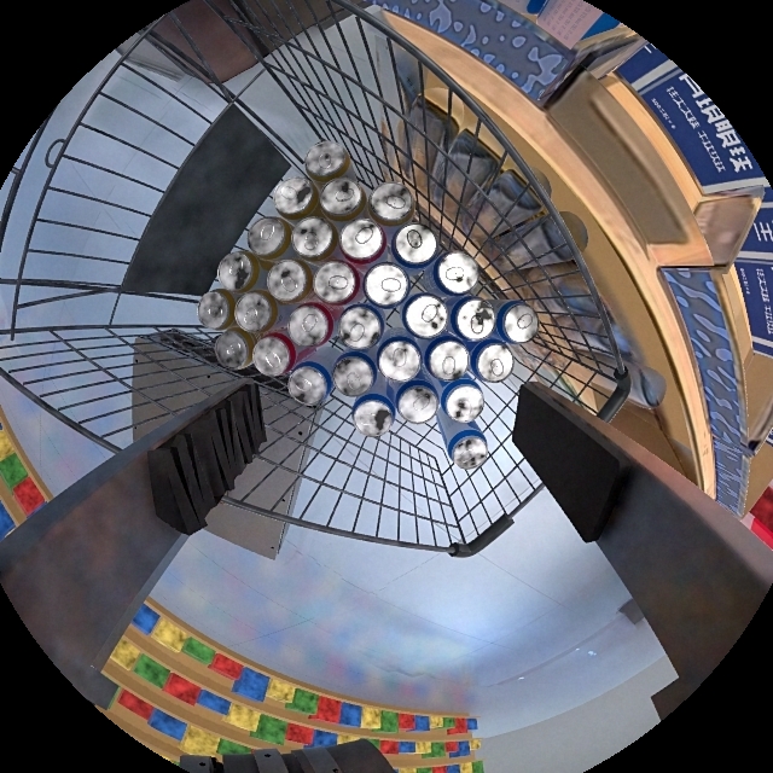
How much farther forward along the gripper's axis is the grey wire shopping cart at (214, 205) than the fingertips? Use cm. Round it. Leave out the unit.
27
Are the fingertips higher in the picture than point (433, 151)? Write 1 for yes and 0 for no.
0
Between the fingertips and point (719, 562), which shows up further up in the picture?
the fingertips
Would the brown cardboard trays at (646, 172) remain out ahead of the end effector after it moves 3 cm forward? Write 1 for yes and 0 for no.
1
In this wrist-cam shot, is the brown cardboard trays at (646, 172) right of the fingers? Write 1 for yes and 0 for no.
1
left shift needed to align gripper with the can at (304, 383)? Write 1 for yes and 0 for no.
1
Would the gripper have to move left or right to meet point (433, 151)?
right
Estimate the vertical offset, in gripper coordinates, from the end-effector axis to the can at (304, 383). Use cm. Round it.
8 down
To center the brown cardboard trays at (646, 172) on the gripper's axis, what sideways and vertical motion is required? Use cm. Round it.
17 to the right, 13 up
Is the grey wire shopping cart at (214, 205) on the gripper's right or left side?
left
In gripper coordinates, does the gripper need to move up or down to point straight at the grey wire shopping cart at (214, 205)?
up
